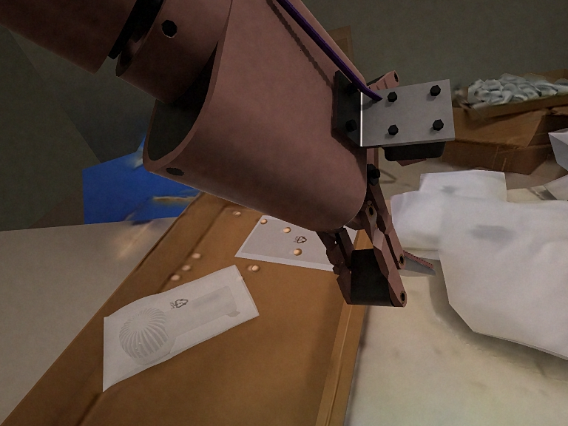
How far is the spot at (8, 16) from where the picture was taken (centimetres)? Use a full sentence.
Measured from the camera, the spot at (8, 16) is 6.9 cm away.

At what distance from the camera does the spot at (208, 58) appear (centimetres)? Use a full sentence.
The depth of the spot at (208, 58) is 8.7 cm.

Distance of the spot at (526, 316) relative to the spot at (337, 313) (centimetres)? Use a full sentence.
The distance separating the spot at (337, 313) and the spot at (526, 316) is roughly 18.6 cm.

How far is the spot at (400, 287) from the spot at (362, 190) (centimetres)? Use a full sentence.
The spot at (362, 190) lies at a distance from the spot at (400, 287) of about 5.6 cm.

